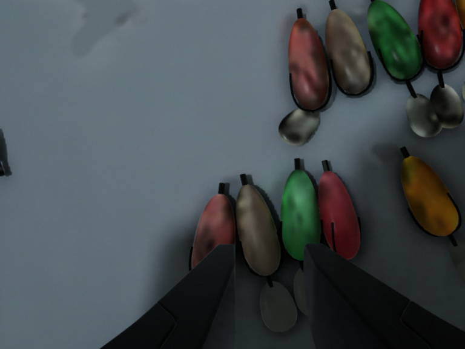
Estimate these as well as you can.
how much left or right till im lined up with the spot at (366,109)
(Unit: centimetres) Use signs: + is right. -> +4.2
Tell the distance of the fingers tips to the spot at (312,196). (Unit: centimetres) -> 5.4
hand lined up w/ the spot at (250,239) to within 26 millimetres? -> Yes.
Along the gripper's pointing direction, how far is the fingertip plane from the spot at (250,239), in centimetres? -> 4.2
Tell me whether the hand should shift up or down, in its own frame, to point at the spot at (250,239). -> down
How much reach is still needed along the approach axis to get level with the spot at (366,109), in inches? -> 2.9
